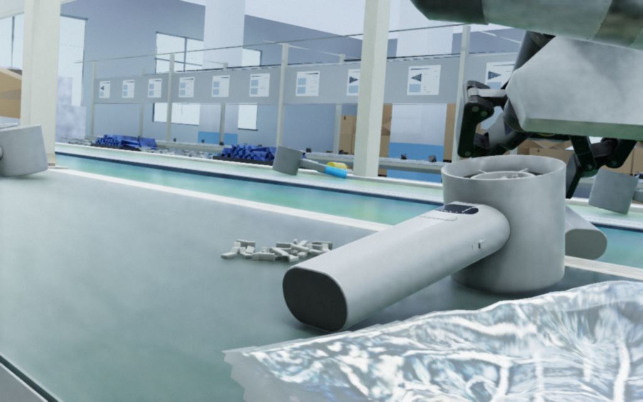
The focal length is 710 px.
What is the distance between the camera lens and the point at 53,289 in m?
0.302

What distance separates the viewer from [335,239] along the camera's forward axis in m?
0.467

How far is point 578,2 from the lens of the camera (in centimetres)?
33.5

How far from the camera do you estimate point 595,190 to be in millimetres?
1004

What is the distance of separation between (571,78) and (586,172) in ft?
0.572

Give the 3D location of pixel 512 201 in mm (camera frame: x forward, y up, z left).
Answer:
(312, 0, -84)

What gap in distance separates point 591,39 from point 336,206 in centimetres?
46.2

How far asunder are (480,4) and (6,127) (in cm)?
68.5

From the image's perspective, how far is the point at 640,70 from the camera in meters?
0.438

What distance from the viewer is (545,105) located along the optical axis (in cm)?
42.8

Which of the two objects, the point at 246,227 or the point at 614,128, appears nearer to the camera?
the point at 614,128

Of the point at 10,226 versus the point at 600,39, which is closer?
the point at 600,39

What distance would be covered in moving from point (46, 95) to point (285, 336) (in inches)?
35.70

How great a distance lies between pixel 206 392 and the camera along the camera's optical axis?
0.193 metres

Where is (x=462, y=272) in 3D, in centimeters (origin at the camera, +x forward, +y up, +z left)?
(33.4, -3.4, -6.6)

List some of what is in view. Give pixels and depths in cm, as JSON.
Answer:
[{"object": "grey fan", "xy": [513, 196], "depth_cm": 31.1}]

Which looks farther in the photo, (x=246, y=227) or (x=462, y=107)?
(x=462, y=107)

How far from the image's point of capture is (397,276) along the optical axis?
26.1 cm
